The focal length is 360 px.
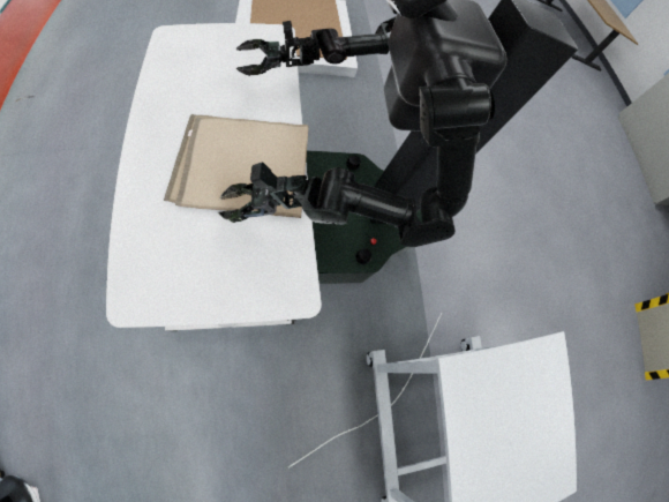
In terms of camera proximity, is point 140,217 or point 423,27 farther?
point 140,217

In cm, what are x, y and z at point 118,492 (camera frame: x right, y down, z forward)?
(-106.0, 117.5, 125.8)

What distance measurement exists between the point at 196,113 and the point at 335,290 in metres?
1.09

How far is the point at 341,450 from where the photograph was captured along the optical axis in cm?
157.2

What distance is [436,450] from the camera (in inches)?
65.22

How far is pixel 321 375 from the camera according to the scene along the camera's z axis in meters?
1.67

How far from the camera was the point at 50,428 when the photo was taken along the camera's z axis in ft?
4.14

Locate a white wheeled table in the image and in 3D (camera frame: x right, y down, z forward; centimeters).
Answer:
(517, 471), at (62.6, 77.2, 97.6)

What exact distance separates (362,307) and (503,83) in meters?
1.30

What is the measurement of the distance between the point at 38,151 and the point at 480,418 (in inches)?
105.23

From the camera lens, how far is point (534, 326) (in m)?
2.01

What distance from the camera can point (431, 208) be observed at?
0.84 metres

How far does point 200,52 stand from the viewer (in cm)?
116.7

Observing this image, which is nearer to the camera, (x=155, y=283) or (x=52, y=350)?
(x=155, y=283)

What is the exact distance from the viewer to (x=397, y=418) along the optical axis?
167.6 cm

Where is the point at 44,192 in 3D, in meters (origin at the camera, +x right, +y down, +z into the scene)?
(-1.698, -0.329, 1.609)

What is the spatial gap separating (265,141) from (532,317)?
6.269 feet
